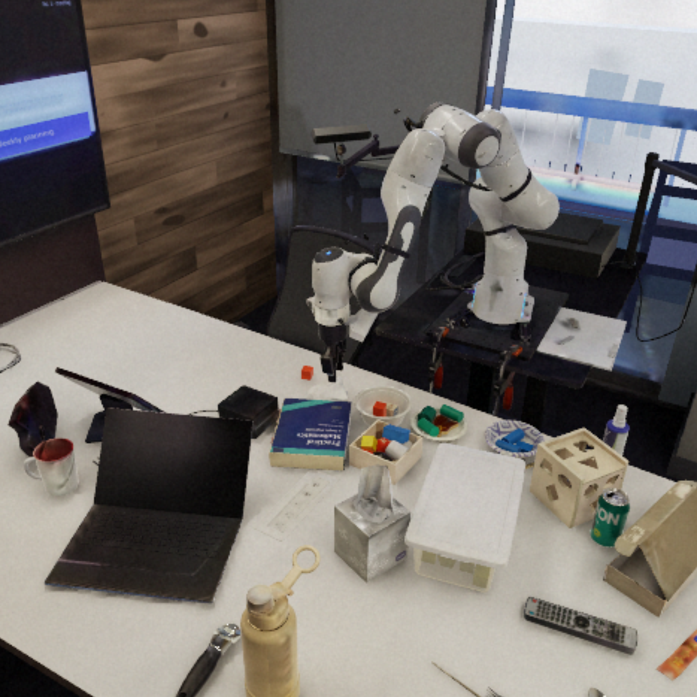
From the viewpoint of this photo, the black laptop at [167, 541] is 1.5 m away.
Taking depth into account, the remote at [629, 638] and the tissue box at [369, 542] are 0.5 m apart.
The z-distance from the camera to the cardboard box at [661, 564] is 1.4 m.
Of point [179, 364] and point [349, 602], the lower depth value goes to point [349, 602].
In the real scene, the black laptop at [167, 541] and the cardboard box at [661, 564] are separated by 1.0 m, point to point.
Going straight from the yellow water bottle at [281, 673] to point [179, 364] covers 1.2 m.
